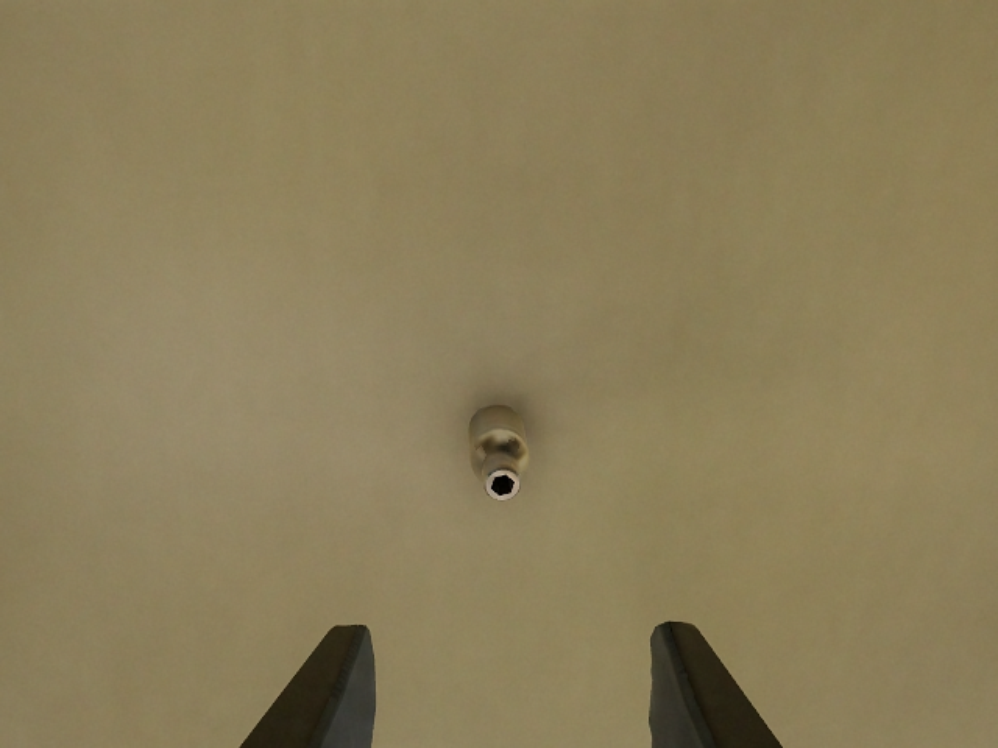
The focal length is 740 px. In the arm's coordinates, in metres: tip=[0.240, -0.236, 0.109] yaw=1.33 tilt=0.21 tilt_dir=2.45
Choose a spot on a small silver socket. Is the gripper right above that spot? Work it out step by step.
Small silver socket: pixel (507, 444)
Where the gripper would land: (489, 484)
Offset right in the picture ≈ 0.003 m
Offset up in the picture ≈ 0.008 m
Picture right, in the arm's axes = (cos(yaw), sin(yaw)) = (cos(1.33), sin(1.33)) = (0.238, 0.971)
Picture up, in the arm's axes = (-sin(yaw), cos(yaw)) = (-0.971, 0.238)
Move = offset right × picture right + offset up × picture up = 0.003 × (0.238, 0.971) + 0.008 × (-0.971, 0.238) = (-0.007, 0.005) m
Target = tip + move = (0.240, -0.236) + (-0.007, 0.005) = (0.233, -0.231) m
Distance to move = √((-0.007)² + 0.005²) = 0.009 m
Lined up (within 0.02 m)? 0.009 < 0.02, so yes
